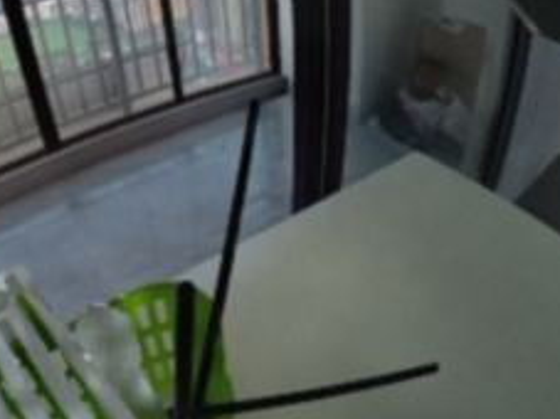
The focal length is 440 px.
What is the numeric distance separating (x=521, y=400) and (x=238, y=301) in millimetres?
302

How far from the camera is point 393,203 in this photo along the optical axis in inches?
22.99

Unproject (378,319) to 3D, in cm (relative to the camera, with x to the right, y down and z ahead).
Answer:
(10.1, 10.5, 42.2)

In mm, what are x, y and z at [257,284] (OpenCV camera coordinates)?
(-23, 78, 454)

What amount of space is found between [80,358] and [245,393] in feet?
0.737

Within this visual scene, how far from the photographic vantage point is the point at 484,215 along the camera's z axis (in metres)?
0.574

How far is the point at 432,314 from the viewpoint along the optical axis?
43.0cm

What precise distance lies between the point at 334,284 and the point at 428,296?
104 millimetres

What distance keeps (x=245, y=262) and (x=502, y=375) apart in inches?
11.72

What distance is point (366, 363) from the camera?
0.379 metres

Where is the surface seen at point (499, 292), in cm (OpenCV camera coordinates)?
(25.7, 8.4, 45.9)

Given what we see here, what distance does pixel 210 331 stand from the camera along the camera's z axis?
243 millimetres

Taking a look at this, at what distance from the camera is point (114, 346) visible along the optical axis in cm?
25.6

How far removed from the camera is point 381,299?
44.4 centimetres

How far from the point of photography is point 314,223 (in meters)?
0.542

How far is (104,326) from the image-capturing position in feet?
0.818
